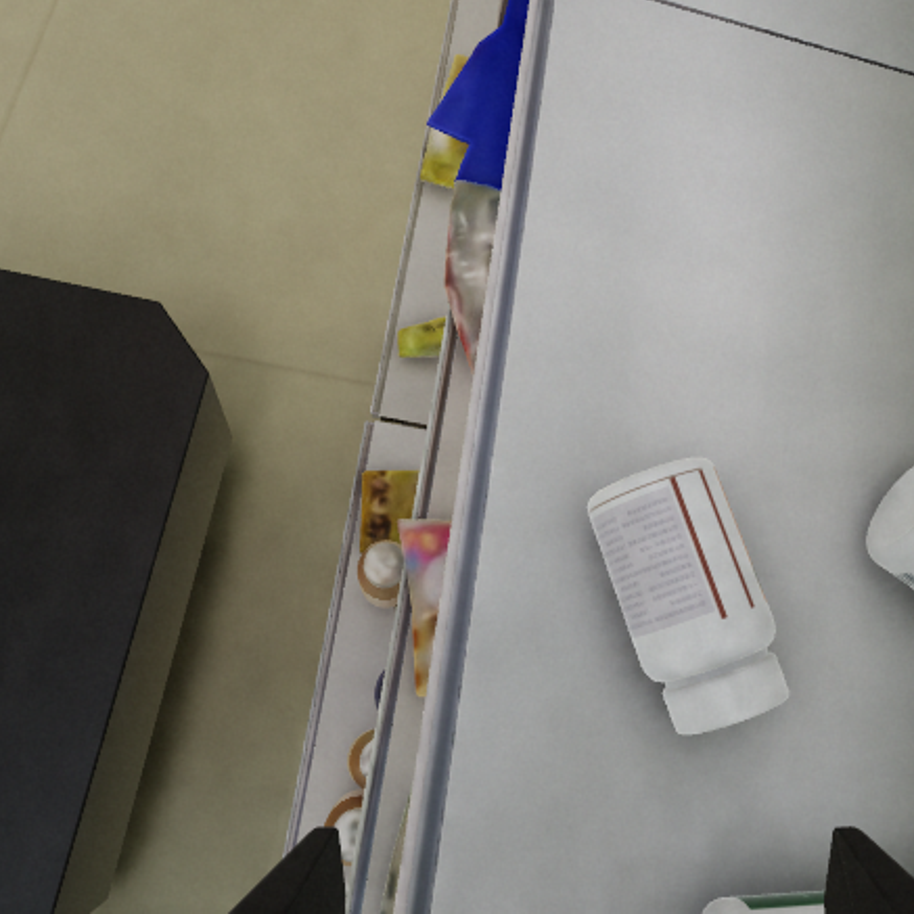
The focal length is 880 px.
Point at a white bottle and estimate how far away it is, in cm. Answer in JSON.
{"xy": [668, 572], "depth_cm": 28.0}
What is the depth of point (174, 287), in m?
1.112
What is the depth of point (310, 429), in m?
1.096
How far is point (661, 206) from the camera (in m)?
0.378
